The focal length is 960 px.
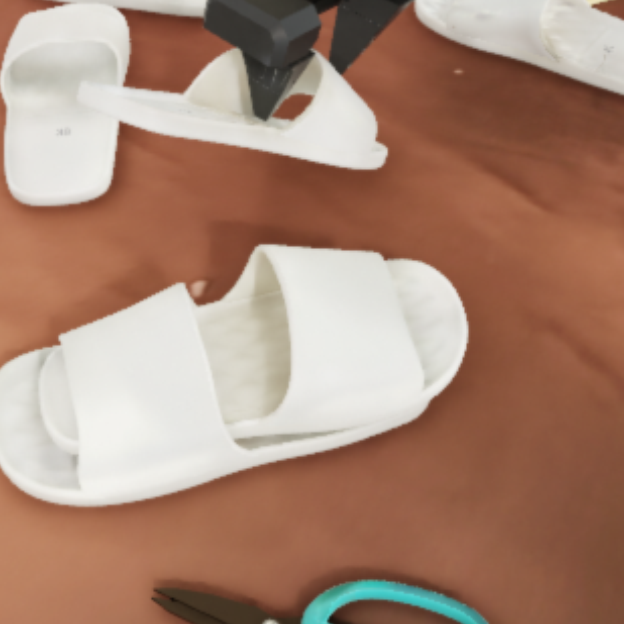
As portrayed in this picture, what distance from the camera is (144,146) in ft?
2.23

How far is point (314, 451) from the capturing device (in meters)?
0.52

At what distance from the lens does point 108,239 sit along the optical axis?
0.62 m

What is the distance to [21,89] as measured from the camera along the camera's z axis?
0.70 m

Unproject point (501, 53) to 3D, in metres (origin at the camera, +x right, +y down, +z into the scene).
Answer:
(0.153, -0.211, 0.768)

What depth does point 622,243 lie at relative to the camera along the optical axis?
0.64 meters

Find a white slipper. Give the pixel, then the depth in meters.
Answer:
(202, 106), 0.614 meters

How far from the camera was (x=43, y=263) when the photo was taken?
0.60 m

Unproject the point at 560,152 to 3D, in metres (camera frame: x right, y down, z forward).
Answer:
(0.178, -0.117, 0.695)

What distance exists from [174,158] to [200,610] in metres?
0.33

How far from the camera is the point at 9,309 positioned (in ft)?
1.89

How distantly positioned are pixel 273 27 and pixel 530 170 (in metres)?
0.24

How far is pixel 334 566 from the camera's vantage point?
19.07 inches
